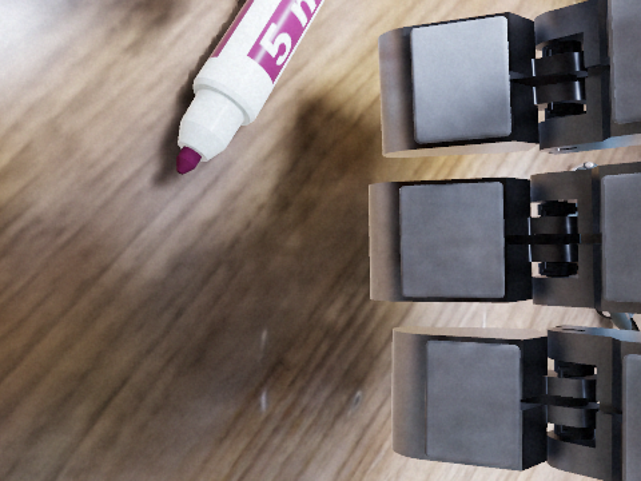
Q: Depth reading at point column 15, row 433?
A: about 13.4 cm
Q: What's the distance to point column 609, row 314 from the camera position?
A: about 27.3 cm
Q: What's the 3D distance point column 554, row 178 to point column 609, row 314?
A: about 15.3 cm
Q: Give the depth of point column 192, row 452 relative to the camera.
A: about 16.2 cm
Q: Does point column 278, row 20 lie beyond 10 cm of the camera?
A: yes
